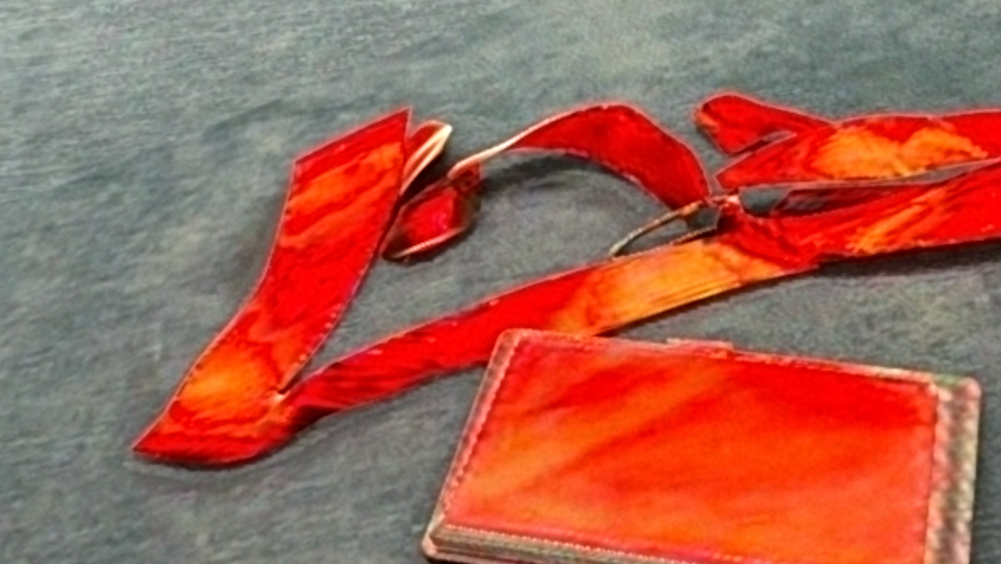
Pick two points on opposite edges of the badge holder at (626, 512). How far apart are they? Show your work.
Real span: about 12.8 cm
Edges: (462, 434), (972, 513)
Span in the image = sqrt((972 - 462)^2 + (513 - 434)^2) = 516 px
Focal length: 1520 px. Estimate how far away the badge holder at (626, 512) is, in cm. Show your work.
Depth = focal length * real span / span in the image = 1520 * 12.8 / 516 = 37.7 cm
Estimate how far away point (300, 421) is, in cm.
40.0
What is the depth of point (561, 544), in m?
0.36
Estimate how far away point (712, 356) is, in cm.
40.9
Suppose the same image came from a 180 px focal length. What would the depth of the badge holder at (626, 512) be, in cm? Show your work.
Depth = focal length * real span / span in the image = 180 * 12.8 / 516 = 4.5 cm
